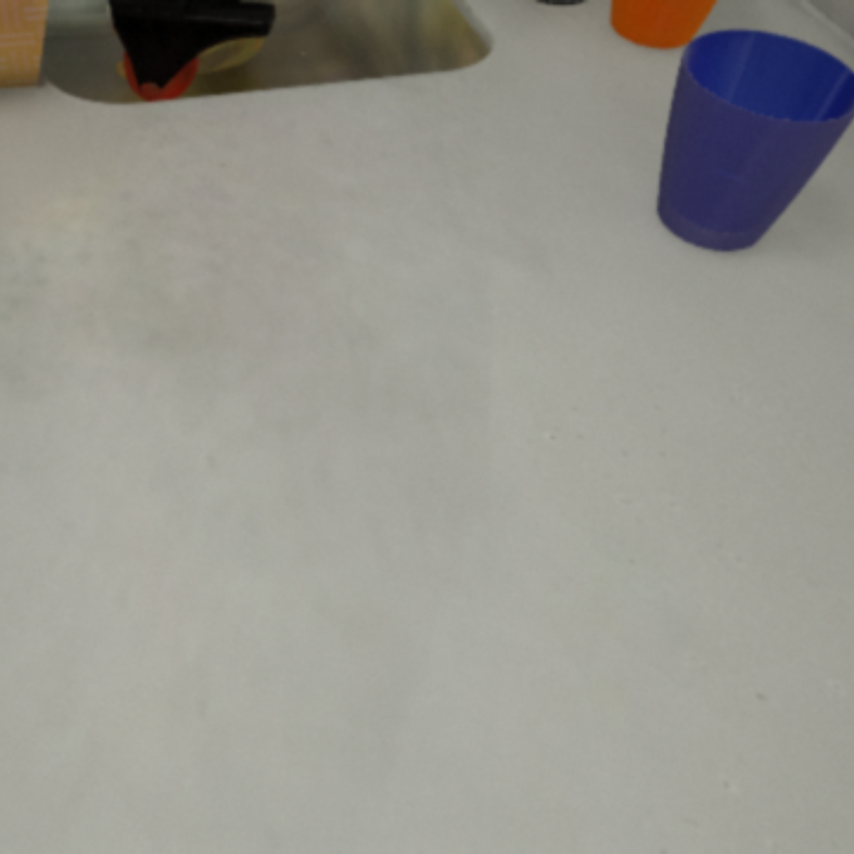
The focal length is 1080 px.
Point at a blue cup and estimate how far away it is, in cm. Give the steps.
Position in the image: (729, 134)
Opposite edges: (729, 251), (783, 35)
Size in the image = sqrt((783 - 729)^2 + (251 - 35)^2) = 223 px
Actual size: about 9.9 cm
Depth = focal length * actual size / size in the image = 1080 * 9.9 / 223 = 47.9 cm
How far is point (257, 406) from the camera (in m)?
0.428
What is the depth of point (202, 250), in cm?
49.1
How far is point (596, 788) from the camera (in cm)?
32.9
